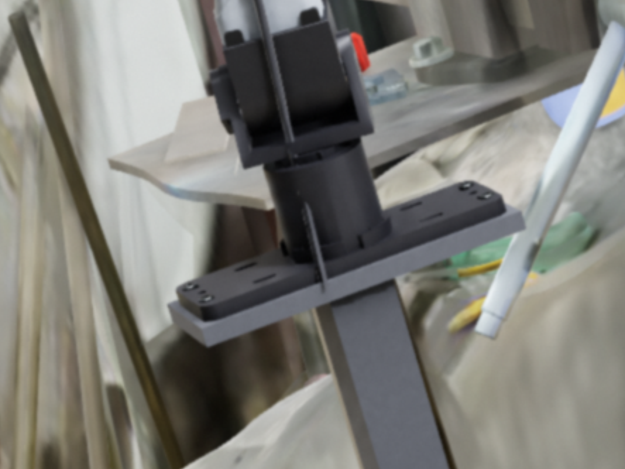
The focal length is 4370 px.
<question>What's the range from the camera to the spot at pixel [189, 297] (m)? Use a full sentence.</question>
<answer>In this image, the depth of the spot at pixel [189, 297] is roughly 2.63 m.</answer>
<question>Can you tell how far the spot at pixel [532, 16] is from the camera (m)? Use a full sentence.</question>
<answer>In camera coordinates, the spot at pixel [532, 16] has a depth of 2.98 m.</answer>
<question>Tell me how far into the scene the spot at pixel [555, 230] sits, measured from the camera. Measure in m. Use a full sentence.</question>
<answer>In camera coordinates, the spot at pixel [555, 230] has a depth of 3.52 m.</answer>
